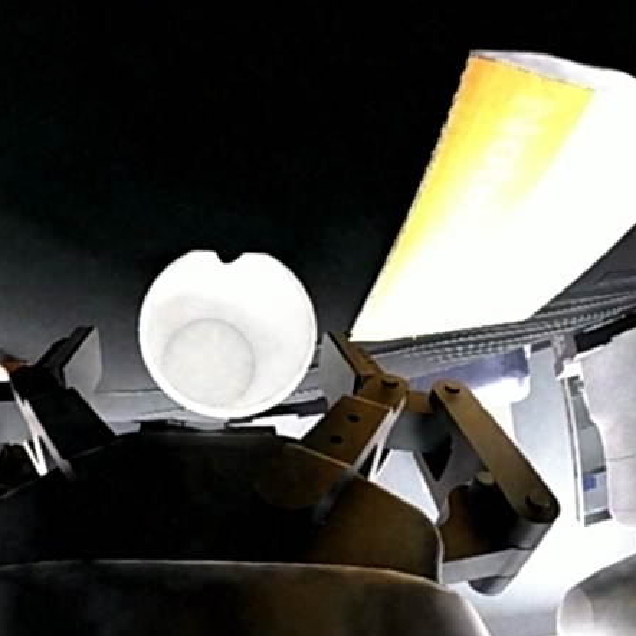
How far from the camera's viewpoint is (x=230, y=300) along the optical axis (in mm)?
203

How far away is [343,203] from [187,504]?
115 mm

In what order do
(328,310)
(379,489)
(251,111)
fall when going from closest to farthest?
(379,489) → (251,111) → (328,310)

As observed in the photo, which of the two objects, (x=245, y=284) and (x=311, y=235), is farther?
(x=245, y=284)

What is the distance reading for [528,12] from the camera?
71mm

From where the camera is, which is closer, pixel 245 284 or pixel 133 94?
pixel 133 94

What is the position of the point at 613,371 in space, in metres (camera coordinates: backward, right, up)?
(-0.383, 0.361, -0.074)

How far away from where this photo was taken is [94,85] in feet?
0.25

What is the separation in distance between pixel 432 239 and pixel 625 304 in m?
0.32

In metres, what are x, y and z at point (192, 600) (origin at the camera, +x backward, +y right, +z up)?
(-0.022, -0.007, -0.020)

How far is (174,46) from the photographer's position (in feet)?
0.24

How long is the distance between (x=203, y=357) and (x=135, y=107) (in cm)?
15.2

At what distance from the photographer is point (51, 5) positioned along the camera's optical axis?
0.05 meters

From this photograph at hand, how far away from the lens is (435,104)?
0.332 ft

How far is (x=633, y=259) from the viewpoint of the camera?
227mm

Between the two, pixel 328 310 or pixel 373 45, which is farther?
pixel 328 310

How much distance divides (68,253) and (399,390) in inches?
5.81

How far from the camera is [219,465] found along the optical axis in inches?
2.83

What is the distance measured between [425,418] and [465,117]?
3.35 inches

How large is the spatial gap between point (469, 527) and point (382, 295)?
147mm

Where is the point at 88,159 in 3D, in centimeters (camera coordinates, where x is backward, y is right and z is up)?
(-10.0, -7.1, 5.0)

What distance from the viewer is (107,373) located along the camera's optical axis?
34.6 centimetres

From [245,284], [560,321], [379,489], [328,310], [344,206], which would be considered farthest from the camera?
[560,321]
